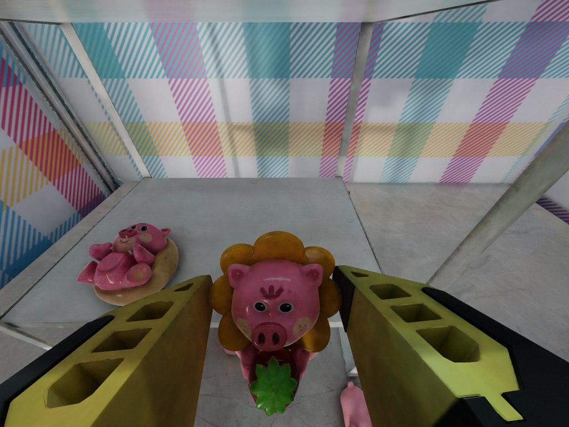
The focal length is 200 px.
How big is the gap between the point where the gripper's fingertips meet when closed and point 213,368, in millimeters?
240

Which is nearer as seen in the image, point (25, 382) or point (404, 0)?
point (25, 382)

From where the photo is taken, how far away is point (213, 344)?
0.883ft

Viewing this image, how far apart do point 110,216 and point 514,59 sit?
2.450 ft

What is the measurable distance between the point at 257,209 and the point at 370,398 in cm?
19.0

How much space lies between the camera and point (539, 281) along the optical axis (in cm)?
33.9

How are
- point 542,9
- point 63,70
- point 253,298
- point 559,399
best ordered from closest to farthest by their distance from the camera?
point 559,399 → point 253,298 → point 542,9 → point 63,70

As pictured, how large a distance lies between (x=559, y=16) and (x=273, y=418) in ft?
2.562

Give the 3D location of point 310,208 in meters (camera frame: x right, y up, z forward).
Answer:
(0.031, 0.006, 0.235)

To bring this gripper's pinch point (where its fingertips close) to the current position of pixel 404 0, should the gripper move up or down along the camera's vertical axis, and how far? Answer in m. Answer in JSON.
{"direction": "up", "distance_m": 0.118}

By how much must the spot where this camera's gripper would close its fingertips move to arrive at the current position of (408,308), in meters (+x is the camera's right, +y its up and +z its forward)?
(0.042, 0.002, -0.035)

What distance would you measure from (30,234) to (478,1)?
0.701m

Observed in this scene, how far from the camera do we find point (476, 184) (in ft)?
1.848

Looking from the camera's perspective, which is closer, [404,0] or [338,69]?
[404,0]

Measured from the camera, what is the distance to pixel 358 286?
2.83 inches

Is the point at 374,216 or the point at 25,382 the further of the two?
the point at 374,216

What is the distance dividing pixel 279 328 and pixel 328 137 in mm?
501

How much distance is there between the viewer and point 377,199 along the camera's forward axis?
20.14 inches

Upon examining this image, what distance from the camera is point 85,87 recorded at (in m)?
0.436

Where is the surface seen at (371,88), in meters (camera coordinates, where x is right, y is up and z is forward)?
(0.189, 0.272, 0.431)

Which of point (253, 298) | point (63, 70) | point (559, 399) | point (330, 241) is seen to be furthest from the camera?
point (63, 70)

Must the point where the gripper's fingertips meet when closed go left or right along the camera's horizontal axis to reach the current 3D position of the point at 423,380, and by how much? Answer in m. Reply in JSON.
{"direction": "right", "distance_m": 0.034}

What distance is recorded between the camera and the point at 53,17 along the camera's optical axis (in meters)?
0.139

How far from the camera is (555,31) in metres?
0.370

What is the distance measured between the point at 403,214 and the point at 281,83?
0.405 metres

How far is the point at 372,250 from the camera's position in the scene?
188mm

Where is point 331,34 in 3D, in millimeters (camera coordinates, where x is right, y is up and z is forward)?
(89, 339, 376)
